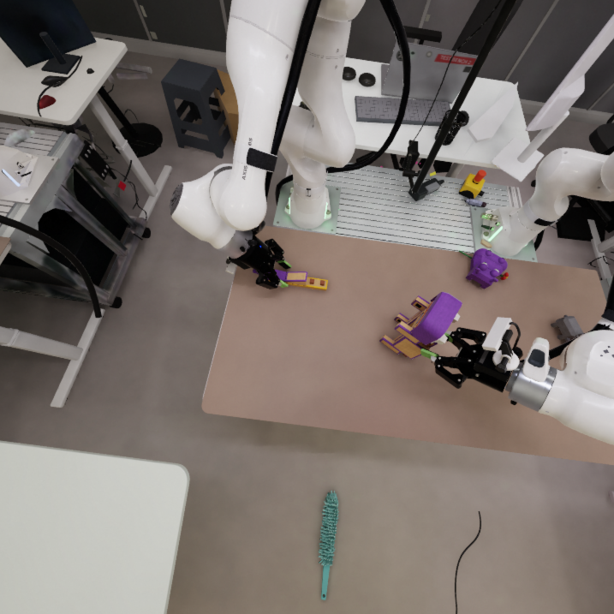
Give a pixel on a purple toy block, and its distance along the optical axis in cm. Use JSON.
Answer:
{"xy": [445, 310], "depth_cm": 55.2}

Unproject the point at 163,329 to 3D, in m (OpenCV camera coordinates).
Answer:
(-0.872, 0.135, 1.642)

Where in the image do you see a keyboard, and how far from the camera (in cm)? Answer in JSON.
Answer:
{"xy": [366, 113], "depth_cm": 115.4}

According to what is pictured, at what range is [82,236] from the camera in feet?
4.714

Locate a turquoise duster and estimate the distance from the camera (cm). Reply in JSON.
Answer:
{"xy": [330, 509], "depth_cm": 130.5}

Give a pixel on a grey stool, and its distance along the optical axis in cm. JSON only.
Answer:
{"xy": [187, 79], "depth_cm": 178.5}

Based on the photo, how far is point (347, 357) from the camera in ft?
2.463

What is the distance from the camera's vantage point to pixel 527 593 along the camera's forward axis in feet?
4.093

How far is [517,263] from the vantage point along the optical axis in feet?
2.899

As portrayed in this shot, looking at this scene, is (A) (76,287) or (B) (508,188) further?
(A) (76,287)

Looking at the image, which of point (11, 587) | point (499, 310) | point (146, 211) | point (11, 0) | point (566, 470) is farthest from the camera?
point (146, 211)

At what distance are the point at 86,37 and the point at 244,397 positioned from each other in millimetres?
1874

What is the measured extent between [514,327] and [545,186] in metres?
0.433

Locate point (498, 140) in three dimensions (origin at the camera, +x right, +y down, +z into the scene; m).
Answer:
(0.850, -0.736, 1.149)

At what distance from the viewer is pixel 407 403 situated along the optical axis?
712 millimetres

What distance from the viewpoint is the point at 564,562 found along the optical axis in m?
1.293

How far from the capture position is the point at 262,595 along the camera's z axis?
1222 mm

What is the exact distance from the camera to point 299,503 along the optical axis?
4.429 ft

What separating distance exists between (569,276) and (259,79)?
1093 mm

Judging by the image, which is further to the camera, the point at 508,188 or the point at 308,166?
the point at 508,188

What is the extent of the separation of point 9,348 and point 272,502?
1709 mm
